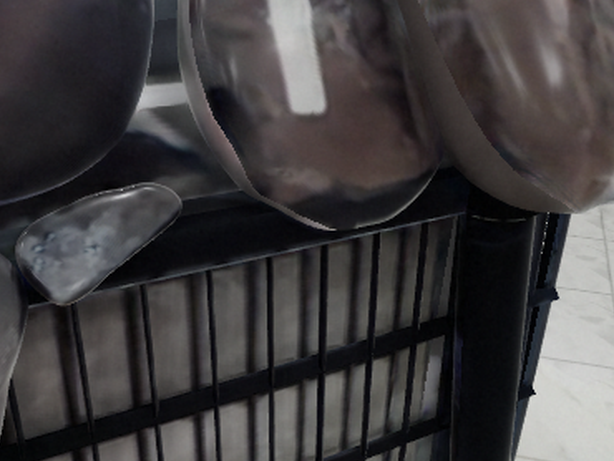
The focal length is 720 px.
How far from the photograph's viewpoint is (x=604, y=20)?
201 millimetres

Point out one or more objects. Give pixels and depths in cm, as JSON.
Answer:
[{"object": "black plastic crate", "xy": [483, 441], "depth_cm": 29.5}, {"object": "brownish-grey packet", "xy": [344, 126], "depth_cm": 21.2}]

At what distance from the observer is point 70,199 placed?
221 millimetres

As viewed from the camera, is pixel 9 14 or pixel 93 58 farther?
pixel 93 58

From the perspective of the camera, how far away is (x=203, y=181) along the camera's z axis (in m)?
0.235

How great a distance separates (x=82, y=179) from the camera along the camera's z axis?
0.228m

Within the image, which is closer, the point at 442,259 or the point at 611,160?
the point at 611,160

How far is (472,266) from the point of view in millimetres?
266

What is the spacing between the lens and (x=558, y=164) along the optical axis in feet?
0.659

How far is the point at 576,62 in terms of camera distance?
0.196 metres

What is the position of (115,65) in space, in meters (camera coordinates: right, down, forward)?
(-0.054, -0.047, 0.206)

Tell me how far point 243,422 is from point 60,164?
0.129 meters

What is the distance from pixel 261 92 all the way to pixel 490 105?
0.065 m

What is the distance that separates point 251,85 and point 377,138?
4.3cm

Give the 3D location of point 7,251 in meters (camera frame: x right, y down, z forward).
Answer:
(-0.077, 0.005, 0.197)

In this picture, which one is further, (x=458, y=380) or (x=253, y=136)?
(x=458, y=380)

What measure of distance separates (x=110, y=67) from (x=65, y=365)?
0.319 feet

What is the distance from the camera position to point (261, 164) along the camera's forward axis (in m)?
0.206
